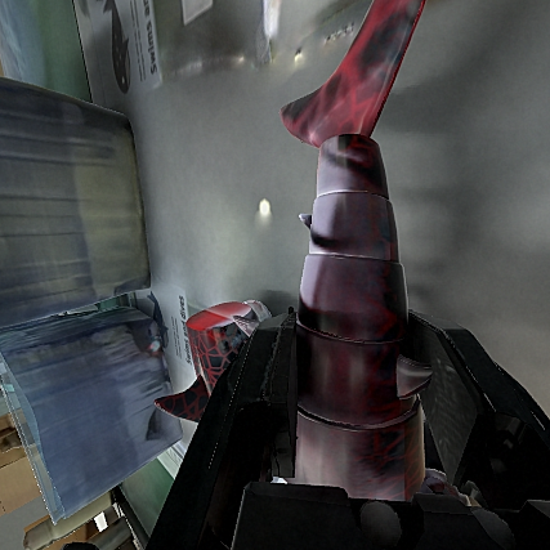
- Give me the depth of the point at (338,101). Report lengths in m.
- about 0.090 meters
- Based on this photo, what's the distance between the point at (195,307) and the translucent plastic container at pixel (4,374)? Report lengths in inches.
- about 7.1 inches
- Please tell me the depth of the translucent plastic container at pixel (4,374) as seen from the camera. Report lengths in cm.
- about 27.1 centimeters
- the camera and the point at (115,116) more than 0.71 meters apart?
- no
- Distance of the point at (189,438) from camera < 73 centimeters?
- yes
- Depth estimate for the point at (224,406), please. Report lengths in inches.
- about 2.4 inches
